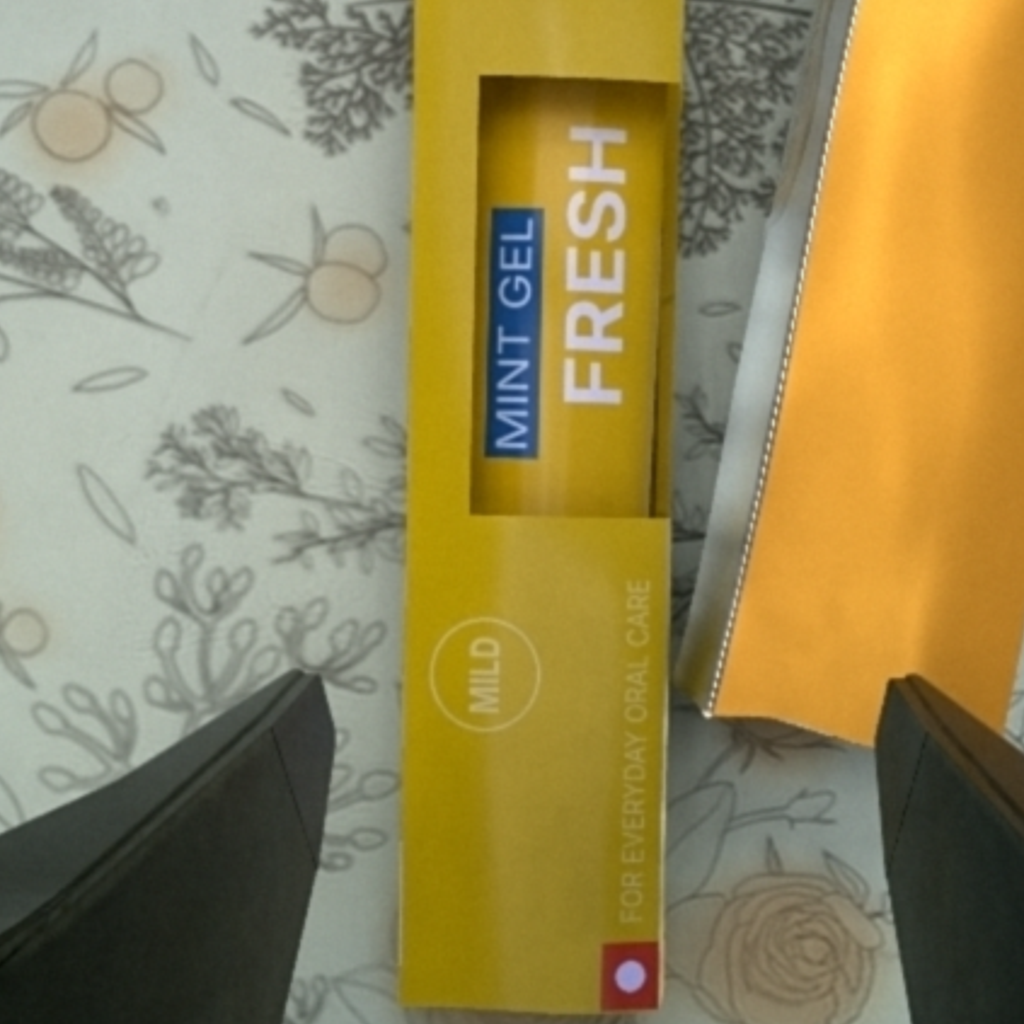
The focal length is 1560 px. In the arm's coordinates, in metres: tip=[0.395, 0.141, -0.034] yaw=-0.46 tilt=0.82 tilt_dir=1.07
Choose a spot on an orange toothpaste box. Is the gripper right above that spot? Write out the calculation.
Orange toothpaste box: at (928, 519)
Spot straight below the gripper: (585, 597)
Gap right in the picture ≈ 0.042 m
Gap up in the picture ≈ 0.011 m
Picture right, in the arm's axes = (cos(yaw), sin(yaw)) = (cos(-0.46), sin(-0.46)) = (0.896, -0.444)
Picture up, in the arm's axes = (-sin(yaw), cos(yaw)) = (0.444, 0.896)
Move = gap right × picture right + gap up × picture up = 0.042 × (0.896, -0.444) + 0.011 × (0.444, 0.896) = (0.043, -0.009) m
New position = tip + move = (0.395, 0.141) + (0.043, -0.009) = (0.438, 0.132) m
Length of the move = √(0.043² + (-0.009)²) = 0.044 m
Lined up (within 0.02 m)? 0.044 ≥ 0.02, so no
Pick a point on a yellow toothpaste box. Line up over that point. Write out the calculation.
Yellow toothpaste box: at (524, 921)
Spot straight below the gripper: (585, 597)
Gap right in the picture ≈ -0.008 m
Gap up in the picture ≈ -0.043 m
Picture right, in the arm's axes = (cos(yaw), sin(yaw)) = (cos(-0.46), sin(-0.46)) = (0.896, -0.444)
Picture up, in the arm's axes = (-sin(yaw), cos(yaw)) = (0.444, 0.896)
Move = gap right × picture right + gap up × picture up = -0.008 × (0.896, -0.444) + (-0.043) × (0.444, 0.896) = (-0.026, -0.035) m
New position = tip + move = (0.395, 0.141) + (-0.026, -0.035) = (0.369, 0.106) m
Length of the move = √((-0.026)² + (-0.035)²) = 0.044 m
Already lined up (within 0.02 m)? 0.044 ≥ 0.02, so no
